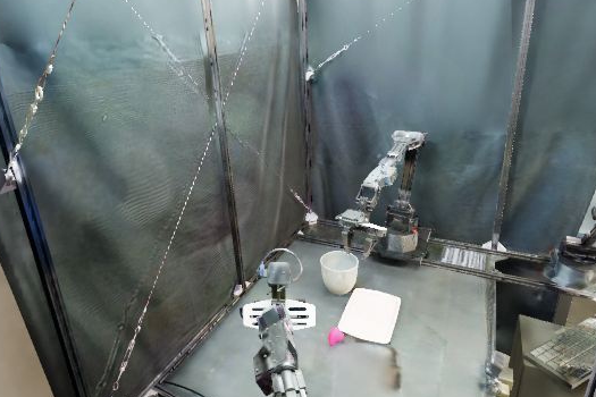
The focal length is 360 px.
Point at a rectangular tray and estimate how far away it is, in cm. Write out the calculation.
Location: (369, 324)
Edges: (345, 307), (394, 322)
Size in pixels = sqrt((394 - 345)**2 + (322 - 307)**2) = 51 px
True size ~ 14.9 cm
Distance from the camera = focal length * true size / size in pixels = 360 * 14.9 / 51 = 105.2 cm
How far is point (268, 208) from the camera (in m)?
1.42
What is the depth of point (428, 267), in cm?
132.4
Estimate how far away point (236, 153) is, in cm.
118.7
